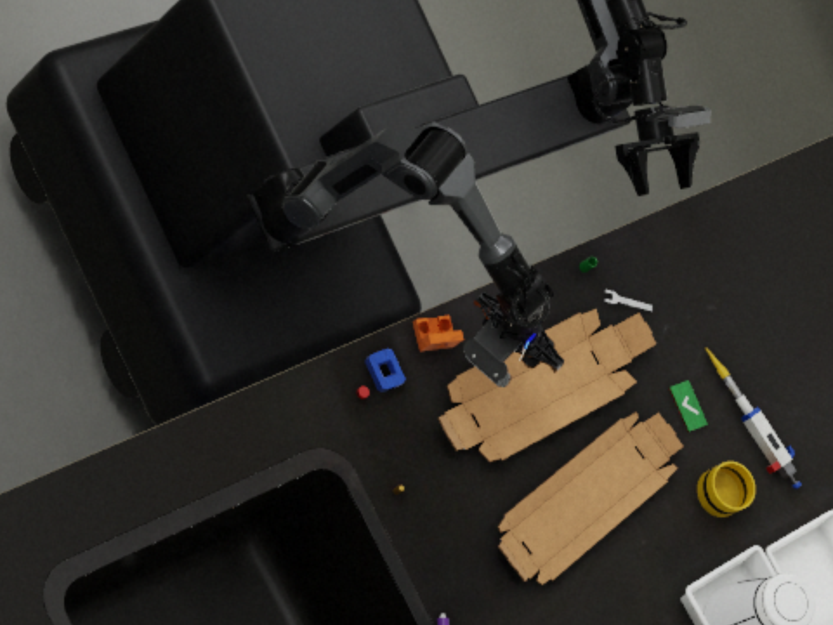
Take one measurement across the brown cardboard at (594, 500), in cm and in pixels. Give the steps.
Actual span ≈ 12.6 cm
Edge pixels: (565, 465), (615, 526)
Span in pixels = √((615 − 565)² + (526 − 465)²) = 79 px
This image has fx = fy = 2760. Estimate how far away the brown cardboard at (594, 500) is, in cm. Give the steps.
Depth = focal length × actual span / span in pixels = 2760 × 12.6 / 79 = 440.2 cm
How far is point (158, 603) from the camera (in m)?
4.330
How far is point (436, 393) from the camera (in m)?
4.318
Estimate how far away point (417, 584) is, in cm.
421.6
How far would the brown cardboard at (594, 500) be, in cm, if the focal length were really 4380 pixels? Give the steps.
Depth = focal length × actual span / span in pixels = 4380 × 12.6 / 79 = 698.6 cm
